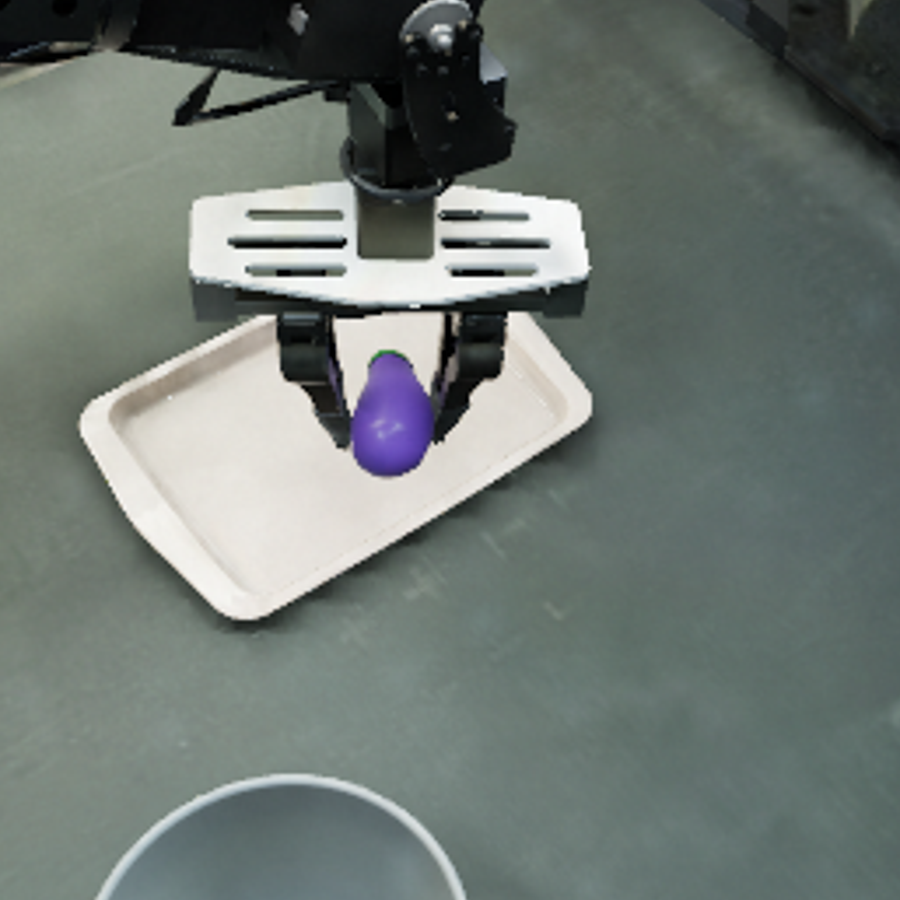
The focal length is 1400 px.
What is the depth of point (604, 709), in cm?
63.7
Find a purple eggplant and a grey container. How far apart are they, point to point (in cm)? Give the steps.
Purple eggplant: pixel (393, 418), depth: about 59.1 cm
Grey container: pixel (232, 873), depth: about 51.8 cm
Offset across the image: about 17.9 cm
Depth offset = 59.1 - 51.8 = 7.3 cm
Total distance = sqrt(offset across the image^2 + depth offset^2) = sqrt(17.9^2 + 7.3^2) = 19.3 cm
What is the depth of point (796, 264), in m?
0.814
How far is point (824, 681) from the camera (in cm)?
66.3
